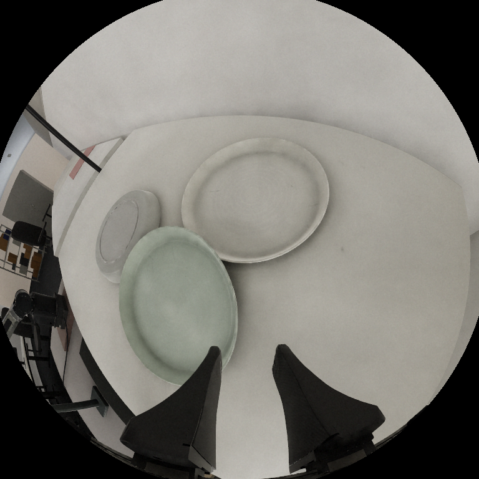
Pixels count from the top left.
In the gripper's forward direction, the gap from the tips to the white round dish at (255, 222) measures 12.3 cm.
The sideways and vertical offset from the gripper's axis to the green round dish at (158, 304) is 10.5 cm left and 2.1 cm down.
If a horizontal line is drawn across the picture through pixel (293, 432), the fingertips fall above it.
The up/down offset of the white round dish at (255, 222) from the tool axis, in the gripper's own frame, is 7.6 cm up.
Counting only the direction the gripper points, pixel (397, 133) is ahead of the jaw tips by 9.6 cm.
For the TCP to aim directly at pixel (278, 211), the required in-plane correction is 4.0 cm right and 8.9 cm up.
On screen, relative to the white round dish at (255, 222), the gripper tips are lower.
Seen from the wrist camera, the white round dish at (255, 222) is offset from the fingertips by 1.3 cm right.
